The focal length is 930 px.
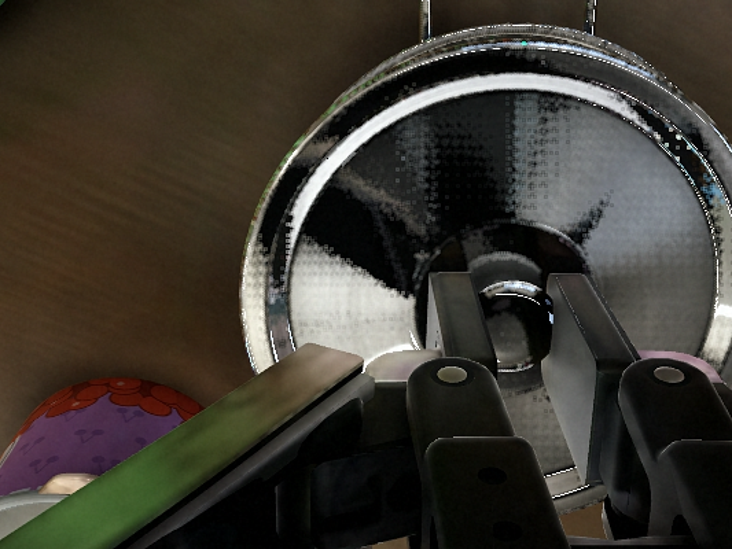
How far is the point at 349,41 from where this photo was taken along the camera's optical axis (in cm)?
21.2

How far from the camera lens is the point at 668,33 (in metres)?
0.212

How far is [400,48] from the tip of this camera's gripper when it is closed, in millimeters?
75

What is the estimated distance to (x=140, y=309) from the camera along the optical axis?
0.775ft

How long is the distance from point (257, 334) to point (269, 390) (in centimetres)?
6.1

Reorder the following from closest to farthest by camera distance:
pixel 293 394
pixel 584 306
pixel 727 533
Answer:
pixel 727 533 → pixel 293 394 → pixel 584 306

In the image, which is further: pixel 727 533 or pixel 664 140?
pixel 664 140

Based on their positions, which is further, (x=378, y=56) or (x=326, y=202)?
(x=378, y=56)

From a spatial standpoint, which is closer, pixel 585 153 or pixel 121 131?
pixel 585 153

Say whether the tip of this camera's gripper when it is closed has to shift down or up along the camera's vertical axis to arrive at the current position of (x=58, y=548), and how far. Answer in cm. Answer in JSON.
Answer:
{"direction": "down", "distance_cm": 1.7}

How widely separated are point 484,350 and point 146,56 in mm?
118

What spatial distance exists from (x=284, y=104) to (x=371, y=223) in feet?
0.200

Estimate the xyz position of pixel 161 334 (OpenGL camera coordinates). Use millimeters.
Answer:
(-52, -15, -239)

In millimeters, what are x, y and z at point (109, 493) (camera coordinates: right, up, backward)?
(-26, -22, -94)

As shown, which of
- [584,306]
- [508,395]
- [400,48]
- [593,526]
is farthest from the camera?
[593,526]

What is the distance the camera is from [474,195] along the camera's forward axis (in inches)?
6.52

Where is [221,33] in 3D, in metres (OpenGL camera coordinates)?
(-0.033, 0.055, -0.212)

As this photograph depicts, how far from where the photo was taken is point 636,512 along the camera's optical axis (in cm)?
13.0

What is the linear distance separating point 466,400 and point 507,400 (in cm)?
6.4

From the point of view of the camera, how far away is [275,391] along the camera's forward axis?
0.373ft

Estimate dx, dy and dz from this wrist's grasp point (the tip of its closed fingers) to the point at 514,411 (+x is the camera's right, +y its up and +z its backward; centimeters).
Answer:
(0.3, -1.8, -1.1)

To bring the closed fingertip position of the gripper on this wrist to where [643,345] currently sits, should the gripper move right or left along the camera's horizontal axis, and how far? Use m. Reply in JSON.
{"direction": "right", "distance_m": 0.027}

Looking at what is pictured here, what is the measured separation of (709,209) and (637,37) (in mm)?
61

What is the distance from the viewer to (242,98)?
217mm

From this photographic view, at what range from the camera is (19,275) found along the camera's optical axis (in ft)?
0.763

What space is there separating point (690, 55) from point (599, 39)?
0.140 ft

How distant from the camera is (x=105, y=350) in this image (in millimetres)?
240
